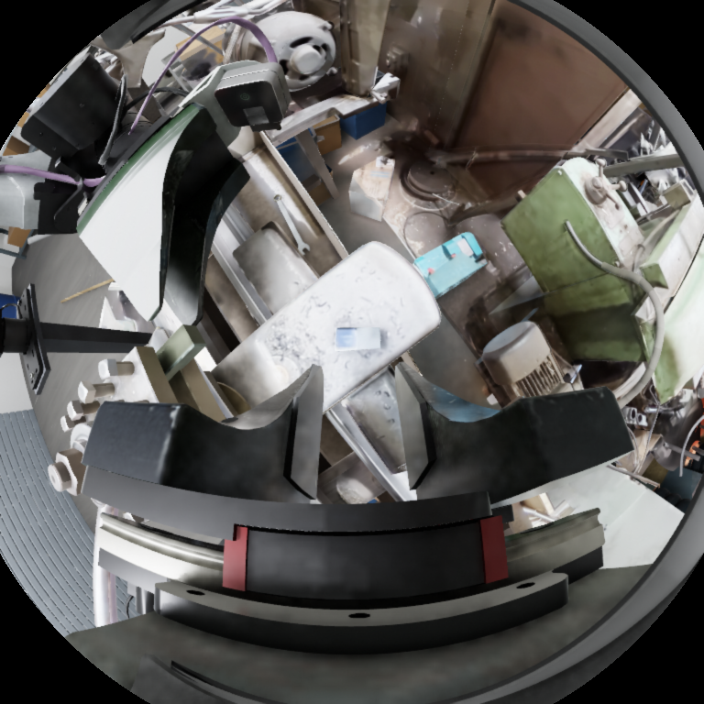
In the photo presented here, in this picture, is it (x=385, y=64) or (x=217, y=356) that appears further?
(x=385, y=64)

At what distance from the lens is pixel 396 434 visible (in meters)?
0.22

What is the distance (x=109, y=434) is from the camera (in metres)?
0.03

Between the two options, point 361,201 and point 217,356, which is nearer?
point 217,356

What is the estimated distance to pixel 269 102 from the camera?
12.1 cm

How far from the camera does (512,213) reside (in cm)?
68.3

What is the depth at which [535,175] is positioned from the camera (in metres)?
0.76

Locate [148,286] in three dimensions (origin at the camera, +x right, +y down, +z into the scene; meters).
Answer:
(-0.100, -0.032, 0.110)

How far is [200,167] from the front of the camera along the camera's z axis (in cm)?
14.0

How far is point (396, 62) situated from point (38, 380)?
1.91 metres

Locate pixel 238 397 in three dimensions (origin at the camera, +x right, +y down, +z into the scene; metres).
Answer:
(-0.083, 0.033, 0.191)

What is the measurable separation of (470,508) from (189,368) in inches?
6.40

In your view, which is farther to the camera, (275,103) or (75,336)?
(75,336)

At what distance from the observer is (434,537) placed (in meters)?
0.02

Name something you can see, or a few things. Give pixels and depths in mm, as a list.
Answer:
- grey-green rectangular bar (169,357): 127 mm
- turquoise rectangular block (463,252): 989 mm
- carton (372,204): 1224 mm
- grey hose (654,296): 276 mm

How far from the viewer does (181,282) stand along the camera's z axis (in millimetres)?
150

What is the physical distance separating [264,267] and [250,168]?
15.67 inches

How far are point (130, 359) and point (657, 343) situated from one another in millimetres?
650
